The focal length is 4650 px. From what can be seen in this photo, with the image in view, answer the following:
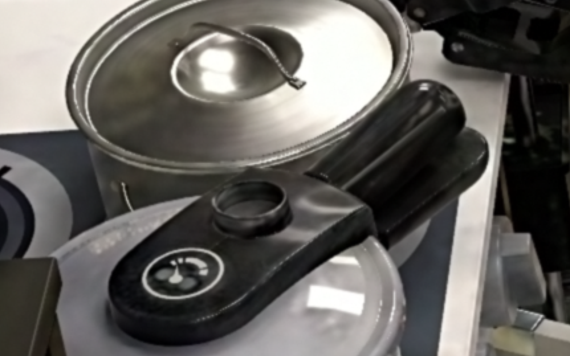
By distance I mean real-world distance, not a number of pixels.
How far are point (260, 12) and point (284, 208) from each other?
0.661 feet

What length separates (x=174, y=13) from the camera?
164.6cm

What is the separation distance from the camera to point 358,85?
1589 millimetres

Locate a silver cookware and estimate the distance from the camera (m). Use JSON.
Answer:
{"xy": [212, 52], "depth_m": 1.618}

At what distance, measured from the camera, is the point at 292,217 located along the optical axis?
4.751 ft

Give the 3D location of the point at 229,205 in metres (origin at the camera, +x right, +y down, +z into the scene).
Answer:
(-0.017, 0.009, 1.457)

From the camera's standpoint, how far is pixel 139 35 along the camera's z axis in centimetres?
163.8

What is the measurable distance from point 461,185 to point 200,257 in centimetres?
10.7

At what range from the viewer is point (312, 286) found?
143.2cm

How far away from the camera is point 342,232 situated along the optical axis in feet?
4.747

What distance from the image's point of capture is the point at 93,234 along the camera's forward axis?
4.864ft

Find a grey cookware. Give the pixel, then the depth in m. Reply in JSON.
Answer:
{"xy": [293, 297], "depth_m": 1.428}

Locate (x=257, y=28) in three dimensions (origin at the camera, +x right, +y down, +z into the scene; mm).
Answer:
(-9, -52, 1619)

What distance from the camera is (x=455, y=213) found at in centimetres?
161.1

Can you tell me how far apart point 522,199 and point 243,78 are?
0.906ft
